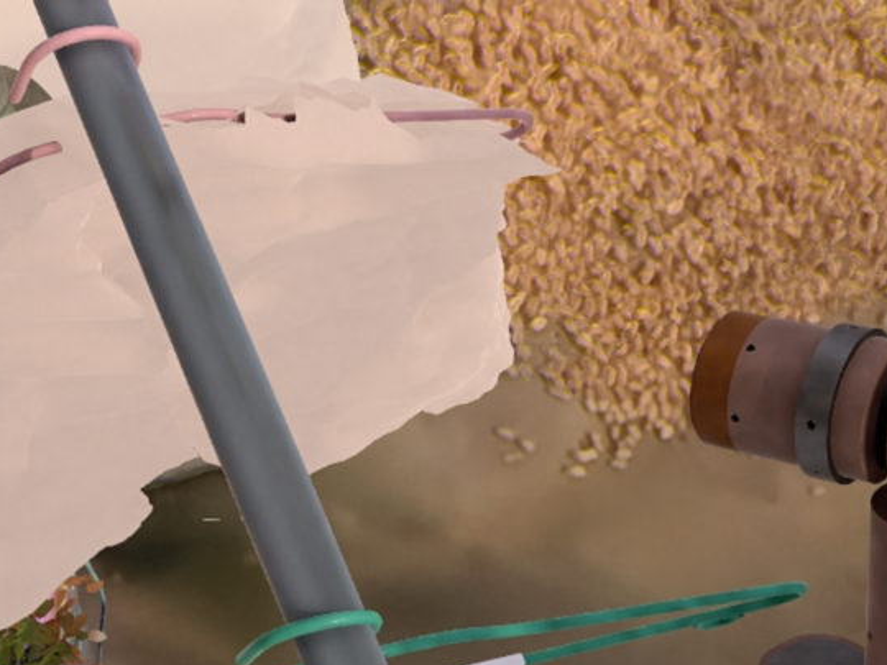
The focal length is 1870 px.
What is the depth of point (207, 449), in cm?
135.7
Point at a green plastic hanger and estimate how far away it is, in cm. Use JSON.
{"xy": [777, 596], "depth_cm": 92.5}
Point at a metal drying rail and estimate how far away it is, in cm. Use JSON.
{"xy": [312, 588], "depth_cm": 71.9}
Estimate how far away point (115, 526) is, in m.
1.281
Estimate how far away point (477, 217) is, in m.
1.086
